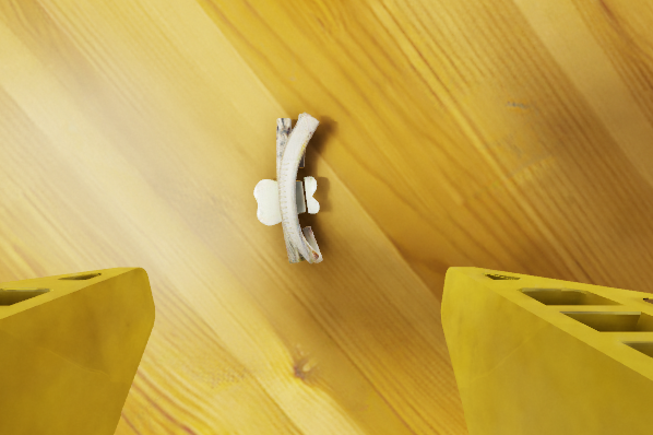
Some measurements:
What's the left-right and up-down distance between where the gripper is pointing and pixel [411, 298]? Give it in millimeters. Use a full sentence.
Aiming the tool tip at pixel [411, 298] without moving forward requires 40 mm right and 47 mm down.
quick check: pixel [426, 138] left or right of the tool tip
Use a full sentence.
Horizontally, pixel [426, 138] is offset from the gripper to the right.
Forward gap along the gripper's pointing direction between gripper tips and pixel [426, 138]? Give it in millimeters. Use a full sentence.
The forward offset of pixel [426, 138] from the gripper's fingertips along the approach axis is 81 mm.
Pixel [394, 344], left or right of the fingertips, and how much? Give it in millimeters. Use a full sentence.
Laterally, pixel [394, 344] lies away from the gripper tips by 33 mm right.
How far forward until the jaws are level with pixel [394, 344]? Give it in millimeters. Use a full sentence.
Pixel [394, 344] lies ahead of the gripper tips, along the gripper axis, by 54 mm.
how far do I still have to push forward to be even with pixel [411, 298]
Give it in millimeters. Use a full sentence.
To be level with pixel [411, 298], the gripper must still advance 60 mm.
